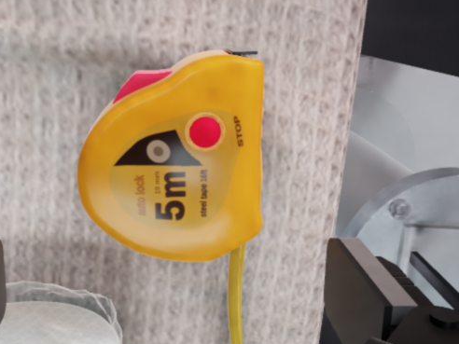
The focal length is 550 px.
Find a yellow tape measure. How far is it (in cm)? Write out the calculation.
Location: (181, 148)
Edge pixels: (82, 204), (260, 208)
Size in the image = √((260 − 82)² + (208 − 204)²) = 178 px
Physical size ≈ 6.2 cm
Distance = focal length × physical size ÷ size in the image = 550 × 6.2 ÷ 178 = 19.2 cm
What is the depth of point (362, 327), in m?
0.119
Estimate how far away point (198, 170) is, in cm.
19.0
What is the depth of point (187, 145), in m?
0.187
